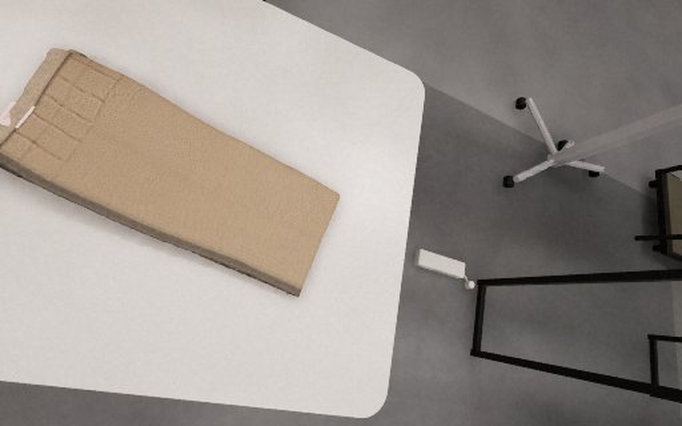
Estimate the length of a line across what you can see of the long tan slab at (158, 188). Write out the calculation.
Physical size ≈ 16.5 cm
Edges: (137, 231), (195, 116)
Size in pixels = √((195 - 137)² + (231 - 116)²) = 129 px
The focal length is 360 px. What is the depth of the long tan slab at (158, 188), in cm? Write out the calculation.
Depth = focal length · physical size / size in pixels = 360 · 16.5 / 129 = 46.0 cm
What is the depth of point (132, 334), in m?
0.418
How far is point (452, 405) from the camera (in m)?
1.458
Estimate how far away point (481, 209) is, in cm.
174.0
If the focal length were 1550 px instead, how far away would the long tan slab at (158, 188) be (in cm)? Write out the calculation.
Depth = focal length · physical size / size in pixels = 1550 · 16.5 / 129 = 198.3 cm
